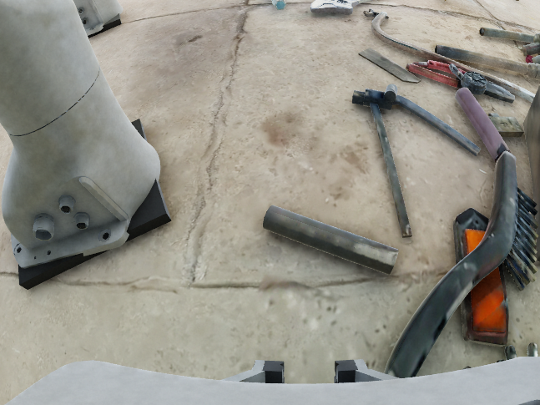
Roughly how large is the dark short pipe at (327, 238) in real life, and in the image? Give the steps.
True size ≈ 12.7 cm
Edge pixels: (264, 216), (395, 262)
Apparent size = √((395 − 264)² + (262 − 216)²) = 139 px
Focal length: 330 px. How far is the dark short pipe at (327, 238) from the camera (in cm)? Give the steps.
Depth = focal length × true size / apparent size = 330 × 12.7 / 139 = 30.2 cm
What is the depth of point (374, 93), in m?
0.41
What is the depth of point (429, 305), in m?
0.24
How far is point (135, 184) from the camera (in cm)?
30.9
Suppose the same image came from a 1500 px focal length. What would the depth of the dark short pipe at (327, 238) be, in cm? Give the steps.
Depth = focal length × true size / apparent size = 1500 × 12.7 / 139 = 137.1 cm
